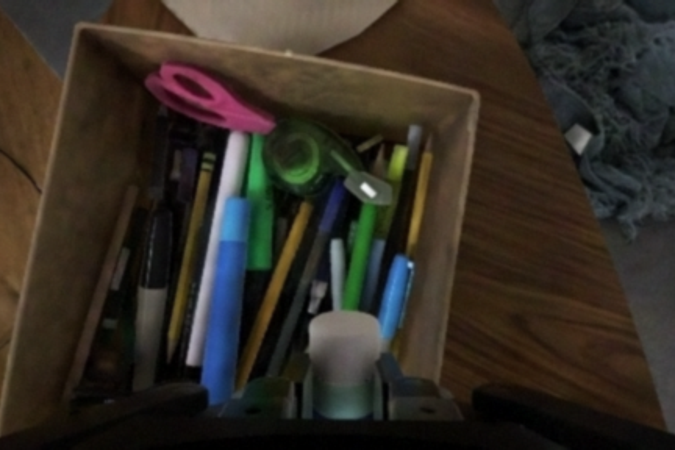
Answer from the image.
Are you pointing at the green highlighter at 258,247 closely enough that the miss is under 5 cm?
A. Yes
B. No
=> B. No
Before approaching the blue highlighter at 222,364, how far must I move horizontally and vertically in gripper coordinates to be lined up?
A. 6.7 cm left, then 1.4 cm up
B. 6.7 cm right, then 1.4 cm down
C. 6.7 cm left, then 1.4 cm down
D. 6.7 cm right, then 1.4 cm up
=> C. 6.7 cm left, then 1.4 cm down
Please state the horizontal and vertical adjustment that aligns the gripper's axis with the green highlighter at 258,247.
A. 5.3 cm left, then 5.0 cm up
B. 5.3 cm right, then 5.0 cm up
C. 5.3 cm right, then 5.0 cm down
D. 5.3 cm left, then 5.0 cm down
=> A. 5.3 cm left, then 5.0 cm up
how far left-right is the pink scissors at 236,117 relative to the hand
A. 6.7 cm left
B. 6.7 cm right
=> A. 6.7 cm left
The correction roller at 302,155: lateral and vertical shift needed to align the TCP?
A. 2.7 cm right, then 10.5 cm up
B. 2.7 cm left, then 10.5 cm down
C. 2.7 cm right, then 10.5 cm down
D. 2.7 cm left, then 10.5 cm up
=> D. 2.7 cm left, then 10.5 cm up
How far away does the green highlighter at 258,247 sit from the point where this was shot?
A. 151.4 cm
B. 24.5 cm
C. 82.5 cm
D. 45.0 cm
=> B. 24.5 cm
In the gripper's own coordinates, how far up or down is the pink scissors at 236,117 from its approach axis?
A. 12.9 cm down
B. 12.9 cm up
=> B. 12.9 cm up
